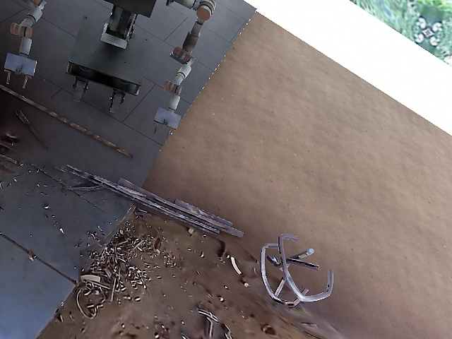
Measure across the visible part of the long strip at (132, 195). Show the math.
Physical size ≈ 104.0 cm
Endpoints: (65, 166), (218, 233)
Apparent size = √((218 − 65)² + (233 − 166)²) = 167 px
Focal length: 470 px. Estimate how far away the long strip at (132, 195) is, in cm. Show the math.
Distance from the camera = focal length × physical size ÷ apparent size = 470 × 104.0 ÷ 167 = 292.7 cm
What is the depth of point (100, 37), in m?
3.167
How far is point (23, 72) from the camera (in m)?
2.502
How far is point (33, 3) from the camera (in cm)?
268.0
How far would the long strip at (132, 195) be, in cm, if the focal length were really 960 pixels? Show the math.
Distance from the camera = focal length × physical size ÷ apparent size = 960 × 104.0 ÷ 167 = 597.8 cm
